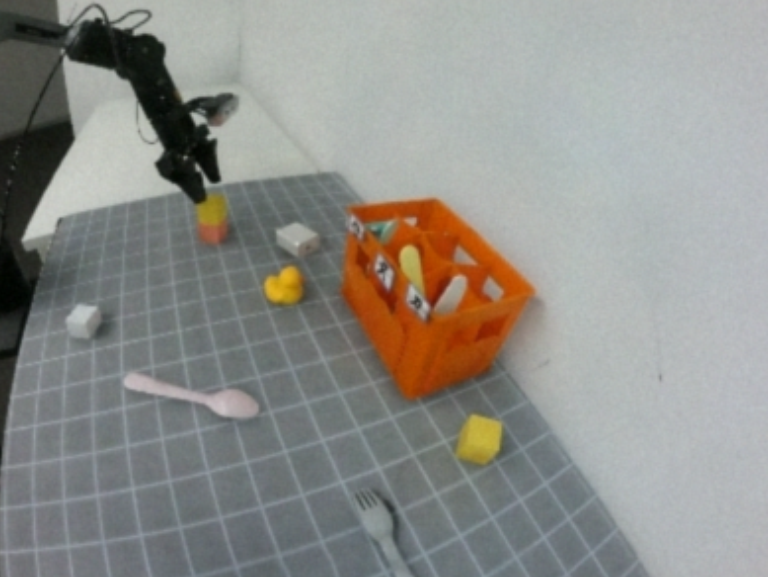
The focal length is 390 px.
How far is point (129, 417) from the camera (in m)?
0.357
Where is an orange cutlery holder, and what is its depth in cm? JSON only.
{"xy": [427, 340], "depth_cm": 35.0}
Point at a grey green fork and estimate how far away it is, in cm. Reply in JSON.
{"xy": [376, 520], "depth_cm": 30.1}
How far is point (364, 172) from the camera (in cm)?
72.5
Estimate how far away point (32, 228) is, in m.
0.656
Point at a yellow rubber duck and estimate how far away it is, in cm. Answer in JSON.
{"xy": [273, 285], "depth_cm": 49.4}
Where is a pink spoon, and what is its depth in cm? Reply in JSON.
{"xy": [231, 404], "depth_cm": 37.4}
